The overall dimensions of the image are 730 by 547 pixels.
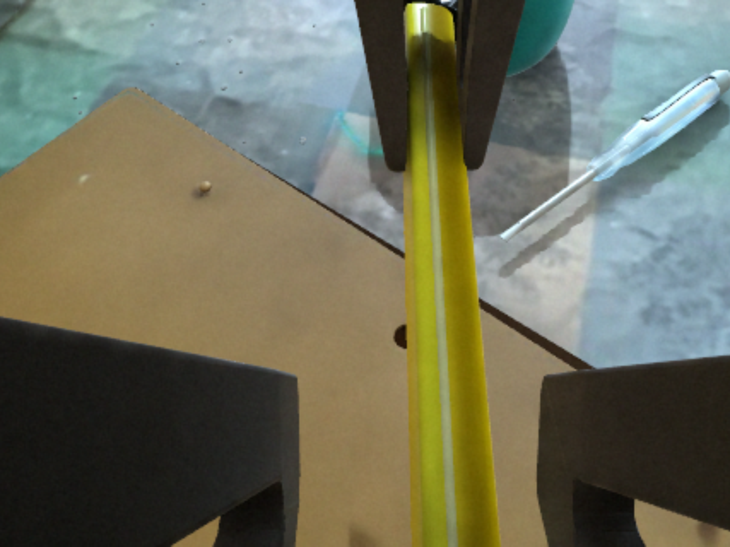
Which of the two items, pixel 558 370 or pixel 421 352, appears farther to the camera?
pixel 558 370

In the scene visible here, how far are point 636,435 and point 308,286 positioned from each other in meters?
0.174

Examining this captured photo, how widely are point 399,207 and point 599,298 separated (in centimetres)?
7.5

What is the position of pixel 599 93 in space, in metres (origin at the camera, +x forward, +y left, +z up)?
(0.303, -0.093, 0.072)

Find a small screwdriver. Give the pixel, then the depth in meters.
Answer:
(635,135), 0.271 meters

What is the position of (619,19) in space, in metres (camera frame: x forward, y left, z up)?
(0.329, -0.111, 0.110)

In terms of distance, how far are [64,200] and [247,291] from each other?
0.072 m

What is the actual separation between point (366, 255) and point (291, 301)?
0.027m

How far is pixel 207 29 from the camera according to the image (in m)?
0.332

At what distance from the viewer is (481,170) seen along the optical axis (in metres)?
0.280

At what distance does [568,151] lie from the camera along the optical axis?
0.284 m

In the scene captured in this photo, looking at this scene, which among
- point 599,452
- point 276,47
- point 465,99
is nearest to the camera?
point 599,452

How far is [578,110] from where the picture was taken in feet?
0.975

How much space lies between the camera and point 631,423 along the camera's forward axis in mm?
56

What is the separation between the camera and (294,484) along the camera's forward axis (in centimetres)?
8.0

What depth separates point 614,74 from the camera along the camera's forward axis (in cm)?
30.9

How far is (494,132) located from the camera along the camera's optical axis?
291mm

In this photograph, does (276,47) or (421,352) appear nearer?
(421,352)
